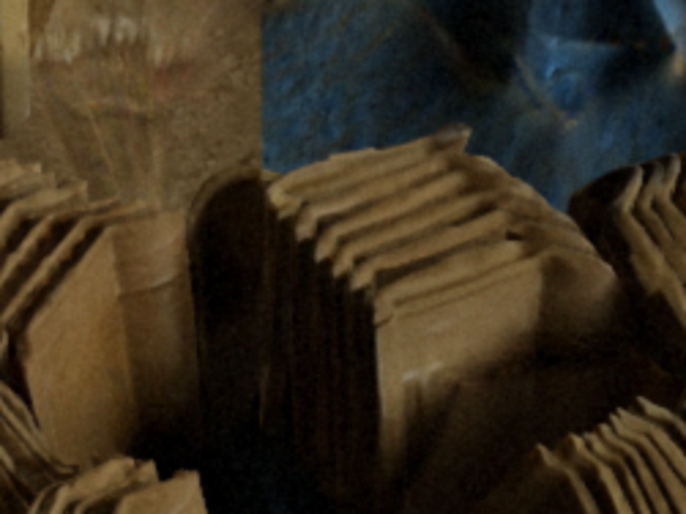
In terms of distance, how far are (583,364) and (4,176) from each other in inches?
19.00

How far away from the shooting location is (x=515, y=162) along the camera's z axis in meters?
1.88

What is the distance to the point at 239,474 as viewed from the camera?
1683 mm

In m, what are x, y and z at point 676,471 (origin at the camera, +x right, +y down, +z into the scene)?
(0.232, 0.152, 1.399)

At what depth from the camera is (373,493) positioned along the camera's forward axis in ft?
5.23

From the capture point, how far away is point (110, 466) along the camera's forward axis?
131.0cm

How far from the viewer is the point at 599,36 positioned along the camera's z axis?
1939 millimetres

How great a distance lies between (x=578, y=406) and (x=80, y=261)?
426 mm

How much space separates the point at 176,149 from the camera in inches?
77.25

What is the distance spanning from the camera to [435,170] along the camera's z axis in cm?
157.5

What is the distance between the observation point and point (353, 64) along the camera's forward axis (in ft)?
6.72

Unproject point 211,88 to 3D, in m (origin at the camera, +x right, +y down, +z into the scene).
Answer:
(-0.137, -0.176, 2.025)

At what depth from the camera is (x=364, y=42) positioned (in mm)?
2063

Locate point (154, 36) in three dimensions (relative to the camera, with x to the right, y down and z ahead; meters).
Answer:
(-0.202, -0.237, 2.073)
